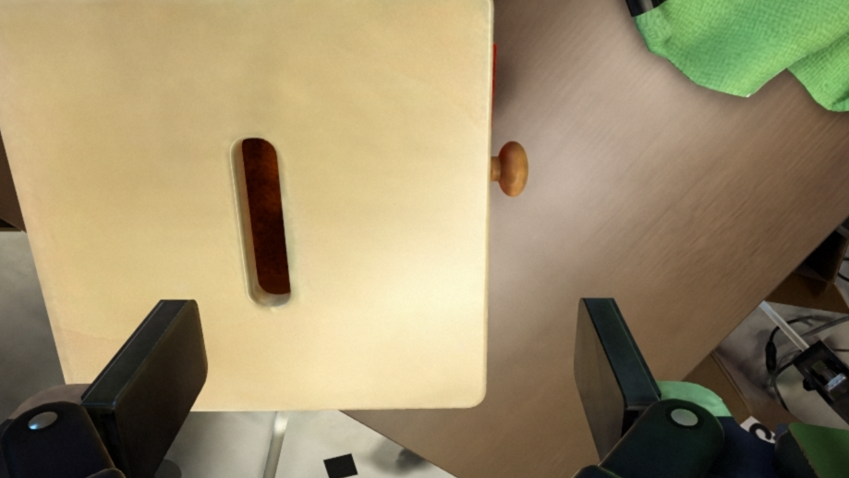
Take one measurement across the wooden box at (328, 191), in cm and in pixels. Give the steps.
Real size ≈ 17.7 cm
Edges: (16, 191), (521, 191)
Size in pixels = 521 − 16 = 505 px
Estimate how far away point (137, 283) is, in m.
0.211
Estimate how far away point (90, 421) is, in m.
0.101
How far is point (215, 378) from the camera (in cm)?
22.5
